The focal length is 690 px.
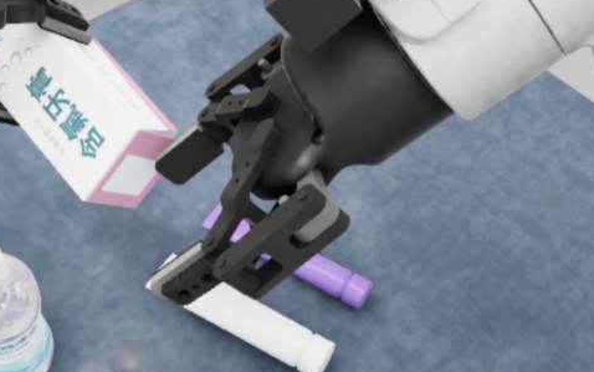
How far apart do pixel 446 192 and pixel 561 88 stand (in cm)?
24.3

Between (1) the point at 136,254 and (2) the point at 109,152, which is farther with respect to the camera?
(1) the point at 136,254

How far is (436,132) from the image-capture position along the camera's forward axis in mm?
796

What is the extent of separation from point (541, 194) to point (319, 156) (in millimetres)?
526

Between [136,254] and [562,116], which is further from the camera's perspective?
[562,116]

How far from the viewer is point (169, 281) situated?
329 mm

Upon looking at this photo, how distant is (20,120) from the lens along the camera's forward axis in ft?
1.363

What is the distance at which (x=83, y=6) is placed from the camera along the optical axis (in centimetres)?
190.1

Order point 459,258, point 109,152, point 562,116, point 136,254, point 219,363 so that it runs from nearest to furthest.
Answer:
point 109,152, point 219,363, point 136,254, point 459,258, point 562,116

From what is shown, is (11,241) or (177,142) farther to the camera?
(11,241)

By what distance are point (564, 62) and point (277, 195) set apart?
6.468ft

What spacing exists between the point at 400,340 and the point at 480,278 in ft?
0.373

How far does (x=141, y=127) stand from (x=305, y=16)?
164 millimetres

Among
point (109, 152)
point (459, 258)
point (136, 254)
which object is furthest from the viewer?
point (459, 258)

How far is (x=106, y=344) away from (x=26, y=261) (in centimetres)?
11.0

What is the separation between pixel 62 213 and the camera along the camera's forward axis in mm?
649

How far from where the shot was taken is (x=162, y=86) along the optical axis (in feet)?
2.516

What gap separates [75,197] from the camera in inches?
26.07

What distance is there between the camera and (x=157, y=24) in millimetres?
824

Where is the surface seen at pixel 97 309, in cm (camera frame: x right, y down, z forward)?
(-17.6, 10.8, 59.7)

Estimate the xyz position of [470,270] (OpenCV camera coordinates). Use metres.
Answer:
(0.171, 0.084, 0.691)

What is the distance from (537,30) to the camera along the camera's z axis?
271 mm

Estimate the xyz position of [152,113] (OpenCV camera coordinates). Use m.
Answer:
(-0.086, -0.043, 0.413)
